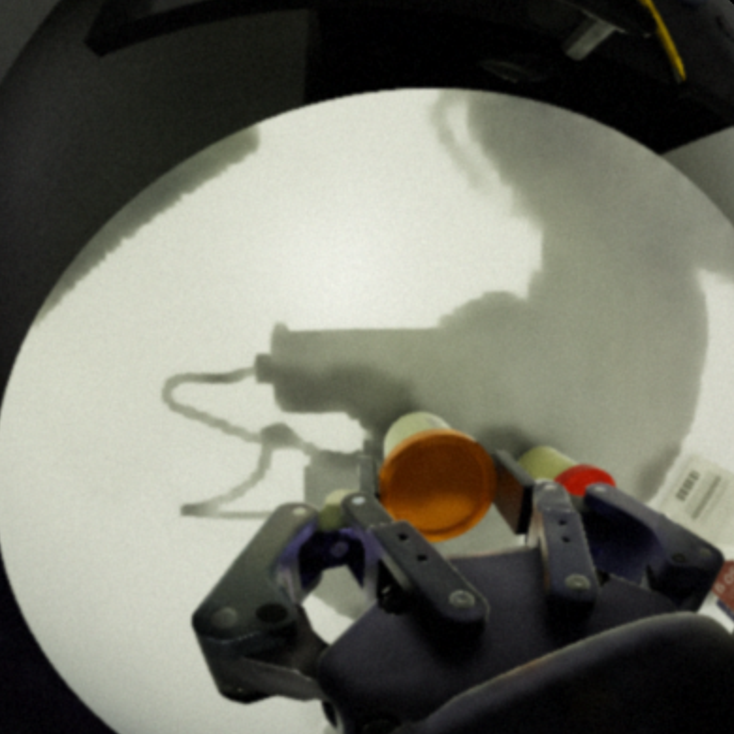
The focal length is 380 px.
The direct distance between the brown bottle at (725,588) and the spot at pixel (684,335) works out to 276 mm.
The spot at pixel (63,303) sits 190 mm from the camera.
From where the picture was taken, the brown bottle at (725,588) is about 209 mm away.
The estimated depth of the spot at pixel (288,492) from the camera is 213 mm.
